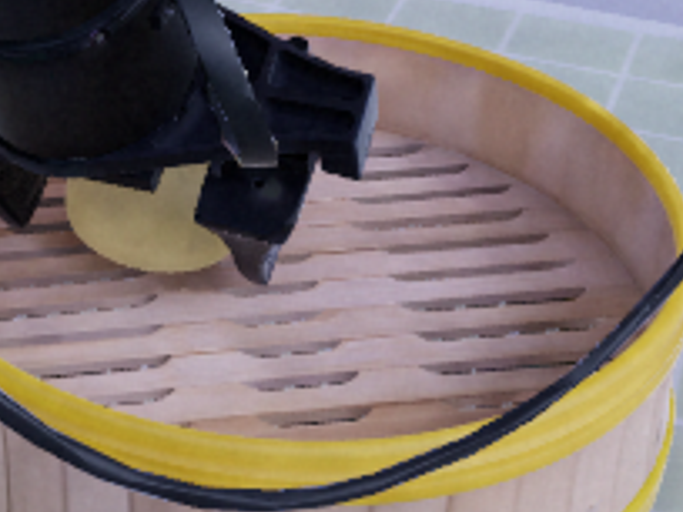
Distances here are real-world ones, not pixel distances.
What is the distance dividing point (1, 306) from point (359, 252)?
0.109 m

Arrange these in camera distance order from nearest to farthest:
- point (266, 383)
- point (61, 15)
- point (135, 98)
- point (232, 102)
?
point (232, 102) → point (61, 15) → point (135, 98) → point (266, 383)

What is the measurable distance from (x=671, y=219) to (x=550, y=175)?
0.232 ft

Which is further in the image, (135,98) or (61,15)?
(135,98)

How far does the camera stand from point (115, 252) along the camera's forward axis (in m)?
0.472

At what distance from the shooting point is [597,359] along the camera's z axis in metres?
0.351

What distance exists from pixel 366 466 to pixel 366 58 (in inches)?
8.05

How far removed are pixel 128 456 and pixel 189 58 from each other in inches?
3.78

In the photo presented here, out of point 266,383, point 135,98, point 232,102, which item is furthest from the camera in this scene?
point 266,383

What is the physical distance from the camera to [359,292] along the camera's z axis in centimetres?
48.9

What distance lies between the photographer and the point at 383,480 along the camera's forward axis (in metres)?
0.314

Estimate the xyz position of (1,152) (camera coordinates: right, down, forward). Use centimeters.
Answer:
(-8.3, -2.5, 40.3)

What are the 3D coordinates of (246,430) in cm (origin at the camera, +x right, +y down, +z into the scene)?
(-2.5, 4.5, 43.7)

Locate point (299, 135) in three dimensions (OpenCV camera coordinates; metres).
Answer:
(-0.010, -0.028, 0.393)

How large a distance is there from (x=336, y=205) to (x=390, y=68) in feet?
0.177

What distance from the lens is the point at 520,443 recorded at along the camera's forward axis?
390mm

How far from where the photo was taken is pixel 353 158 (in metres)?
0.398

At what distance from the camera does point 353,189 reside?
53.4 cm

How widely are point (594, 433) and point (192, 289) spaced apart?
133 mm

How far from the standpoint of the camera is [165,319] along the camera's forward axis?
0.472m

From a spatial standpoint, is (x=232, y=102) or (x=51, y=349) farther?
(x=51, y=349)

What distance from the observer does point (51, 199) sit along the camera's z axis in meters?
0.519
